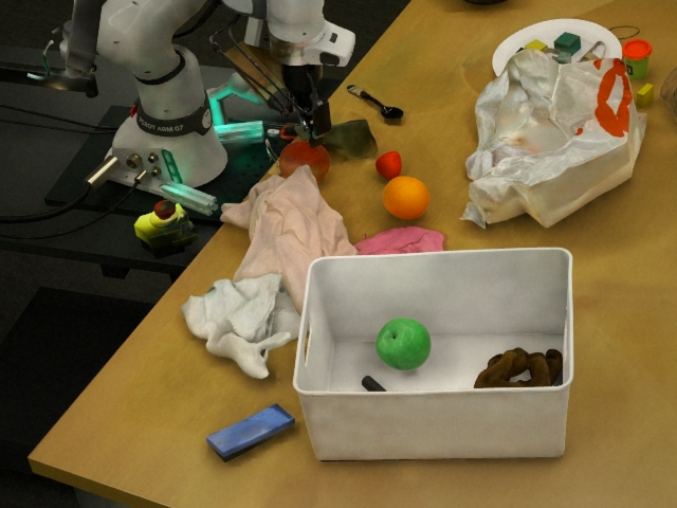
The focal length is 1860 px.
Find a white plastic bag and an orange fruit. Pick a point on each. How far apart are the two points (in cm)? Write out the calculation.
White plastic bag: pixel (569, 149), depth ≈ 287.3 cm
Orange fruit: pixel (412, 193), depth ≈ 294.3 cm
Difference across the image ≈ 24.9 cm
Depth difference = 294.3 − 287.3 = 7.0 cm
Distance = √(difference across the image² + depth difference²) = √(24.9² + 7.0²) = 25.9 cm
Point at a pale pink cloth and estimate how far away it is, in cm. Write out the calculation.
Pixel: (291, 241)
Edges: (232, 278), (338, 212)
Size in pixels = √((338 − 232)² + (278 − 212)²) = 125 px
Real size ≈ 20.0 cm
Distance = focal length × real size / size in pixels = 1860 × 20.0 / 125 = 297.6 cm
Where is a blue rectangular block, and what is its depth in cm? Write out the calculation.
Pixel: (227, 447)
Edges: (213, 450), (288, 413)
Size in pixels = √((288 − 213)² + (450 − 413)²) = 84 px
Real size ≈ 12.1 cm
Distance = focal length × real size / size in pixels = 1860 × 12.1 / 84 = 267.9 cm
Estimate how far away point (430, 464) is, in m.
2.589
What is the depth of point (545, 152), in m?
2.970
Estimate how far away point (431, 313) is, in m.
2.751
